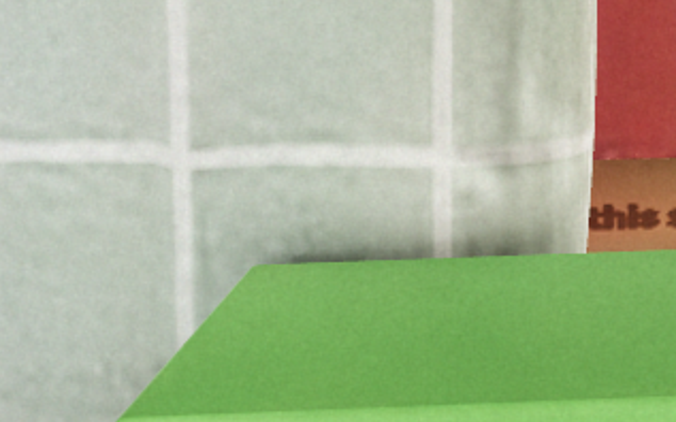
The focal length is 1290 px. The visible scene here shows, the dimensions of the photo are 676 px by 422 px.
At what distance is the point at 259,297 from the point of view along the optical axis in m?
0.16

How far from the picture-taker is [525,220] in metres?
0.19

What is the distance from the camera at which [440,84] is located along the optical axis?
18.4 centimetres

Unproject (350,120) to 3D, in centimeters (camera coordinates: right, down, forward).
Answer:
(0.2, -1.3, 18.6)

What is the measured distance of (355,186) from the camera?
7.36 inches

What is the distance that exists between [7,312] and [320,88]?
0.06 meters

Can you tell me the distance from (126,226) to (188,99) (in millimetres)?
21

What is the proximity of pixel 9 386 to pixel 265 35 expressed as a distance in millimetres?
65

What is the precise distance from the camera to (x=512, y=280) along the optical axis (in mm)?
162

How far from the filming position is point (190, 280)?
0.629 ft

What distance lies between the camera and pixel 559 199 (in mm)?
194

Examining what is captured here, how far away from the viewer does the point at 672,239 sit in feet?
1.84

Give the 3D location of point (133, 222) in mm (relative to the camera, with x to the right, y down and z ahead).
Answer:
(-29, 2, 191)

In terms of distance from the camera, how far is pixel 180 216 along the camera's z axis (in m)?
0.19

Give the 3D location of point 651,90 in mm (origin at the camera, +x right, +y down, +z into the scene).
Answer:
(131, -51, 531)
